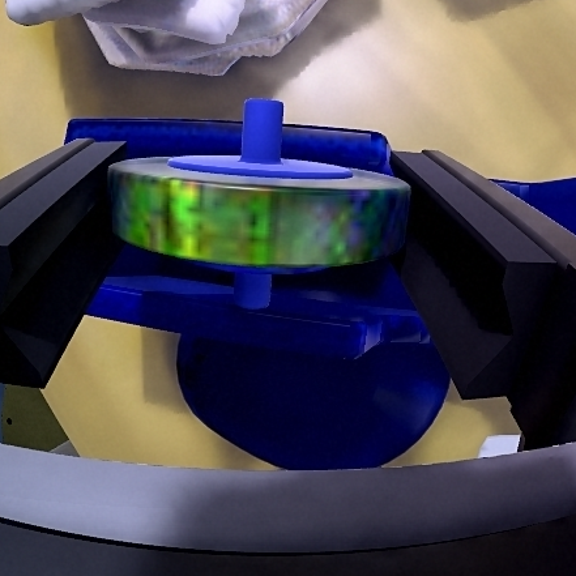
What is the distance between the camera and the tape roll at (276, 199), in cm? Answer in JSON. -> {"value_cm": 6.3}
Estimate the camera's range to the point at (59, 345). In cm, please. Answer in JSON. -> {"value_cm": 6.1}
Would you say the point at (511, 213) or the point at (293, 149) is farther from the camera? Answer in JSON. -> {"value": "point at (293, 149)"}
What's the z-distance of the point at (148, 318) from the camera, in cm? Answer in JSON. -> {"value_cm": 13.4}
Let me check the distance from the point at (511, 213) to the point at (413, 299). In cm, please. Answer in JSON. -> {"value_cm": 2.6}
